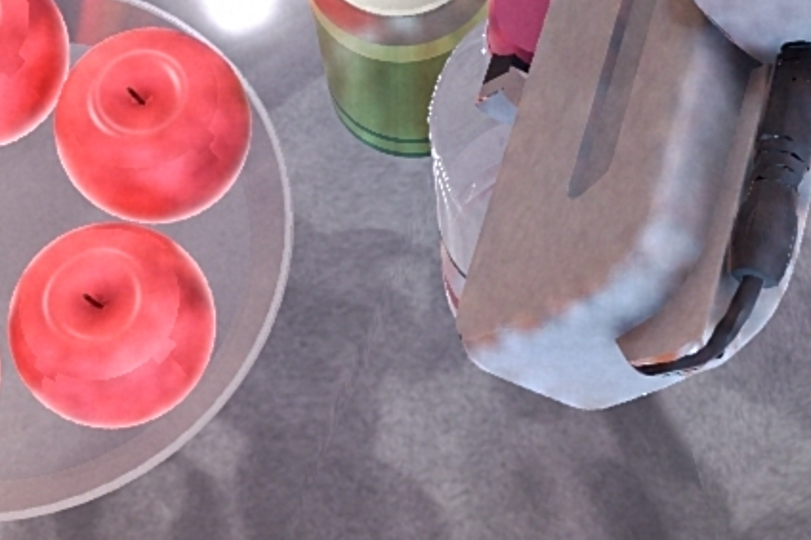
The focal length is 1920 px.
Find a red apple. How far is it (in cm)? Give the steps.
Pixel: (75, 304)
Edges: (8, 325), (215, 325)
Span in the image = 215 - 8 = 207 px
True span ≈ 6.8 cm
Distance from the camera = focal length × true span / span in the image = 1920 × 6.8 / 207 = 63.1 cm
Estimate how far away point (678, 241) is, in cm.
35.1
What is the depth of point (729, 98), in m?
0.362
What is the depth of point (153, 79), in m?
0.669
